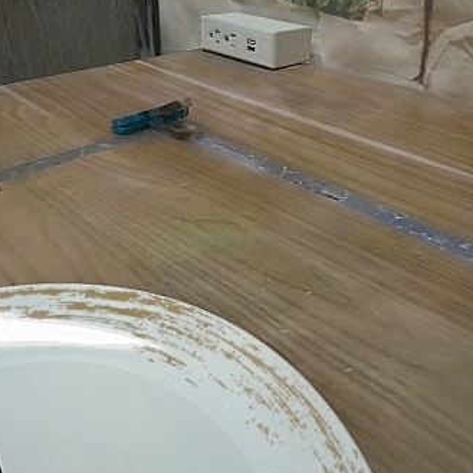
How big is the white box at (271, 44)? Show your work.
Physical span ~ 15.3 cm
Edges: (201, 31), (310, 52)
Span in the image = sqrt((310 - 201)**2 + (52 - 31)**2) = 111 px
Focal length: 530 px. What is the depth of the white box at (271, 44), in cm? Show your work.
Depth = focal length * physical span / span in the image = 530 * 15.3 / 111 = 73.1 cm
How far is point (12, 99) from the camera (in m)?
0.531
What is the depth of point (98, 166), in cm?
40.1
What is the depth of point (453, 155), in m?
0.436
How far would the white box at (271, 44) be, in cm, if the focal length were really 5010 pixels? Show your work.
Depth = focal length * physical span / span in the image = 5010 * 15.3 / 111 = 690.6 cm
